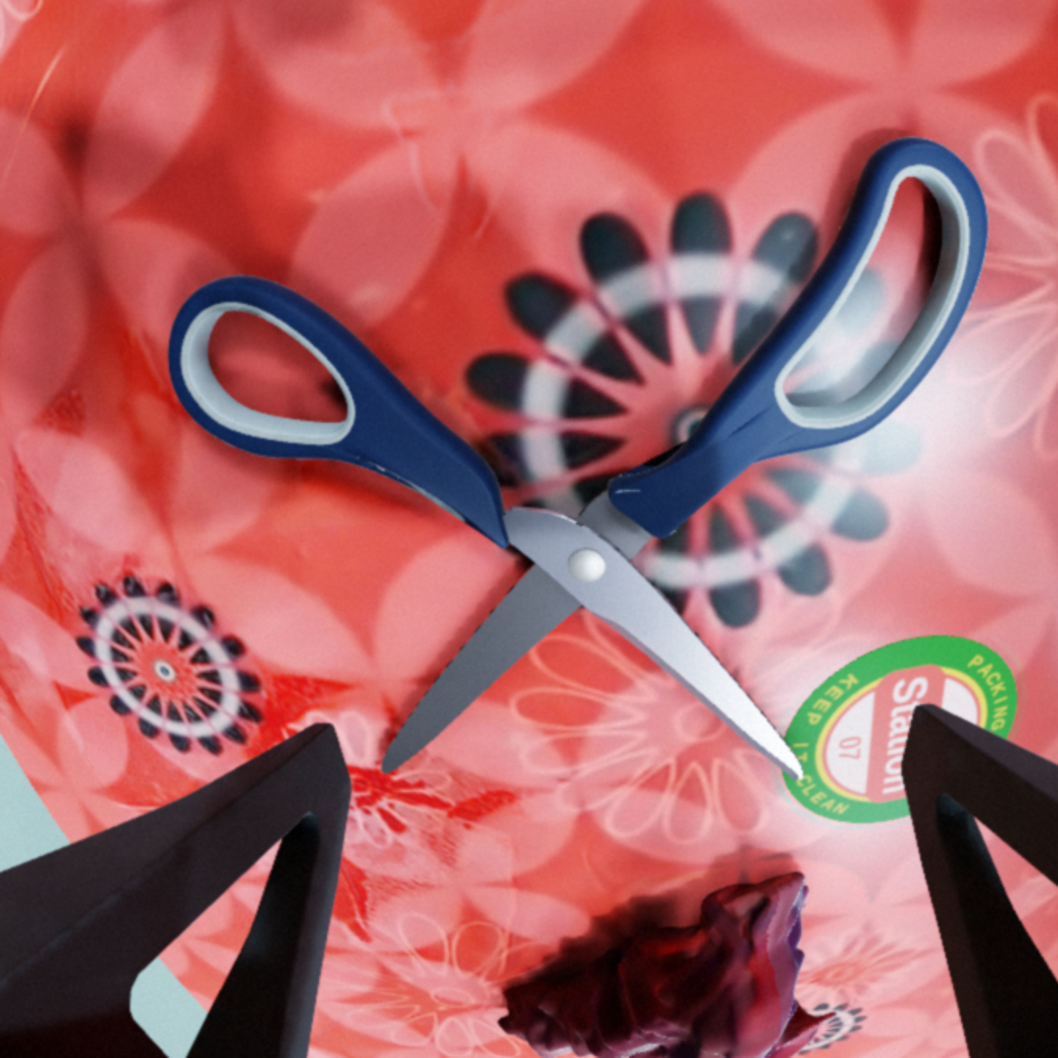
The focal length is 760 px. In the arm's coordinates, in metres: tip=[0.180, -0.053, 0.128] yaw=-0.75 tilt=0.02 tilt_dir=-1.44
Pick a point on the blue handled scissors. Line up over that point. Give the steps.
Blue handled scissors: at (609, 576)
Where the gripper would land: (615, 553)
Error right in the picture ≈ -0.002 m
Error up in the picture ≈ -0.006 m
Picture right, in the arm's axes = (cos(yaw), sin(yaw)) = (cos(-0.75), sin(-0.75)) = (0.732, -0.682)
Picture up, in the arm's axes = (-sin(yaw), cos(yaw)) = (0.682, 0.732)
Move = error right * picture right + error up * picture up = -0.002 * (0.732, -0.682) + (-0.006) * (0.682, 0.732) = (-0.006, -0.003) m
New position = tip + move = (0.180, -0.053) + (-0.006, -0.003) = (0.174, -0.056) m
Distance to move = sqrt((-0.006)^2 + (-0.003)^2) = 0.007 m
Lined up before moving (within 0.02 m)? 0.007 < 0.02, so yes
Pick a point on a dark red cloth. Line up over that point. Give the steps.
Dark red cloth: at (697, 1030)
Where the gripper would land: (615, 553)
Error right in the picture ≈ 0.019 m
Error up in the picture ≈ -0.149 m
Picture right, in the arm's axes = (cos(yaw), sin(yaw)) = (cos(-0.75), sin(-0.75)) = (0.732, -0.682)
Picture up, in the arm's axes = (-sin(yaw), cos(yaw)) = (0.682, 0.732)
Move = error right * picture right + error up * picture up = 0.019 * (0.732, -0.682) + (-0.149) * (0.682, 0.732) = (-0.088, -0.122) m
New position = tip + move = (0.180, -0.053) + (-0.088, -0.122) = (0.092, -0.175) m
Distance to move = sqrt((-0.088)^2 + (-0.122)^2) = 0.150 m
Lined up before moving (within 0.02 m)? 0.150 >= 0.02, so no
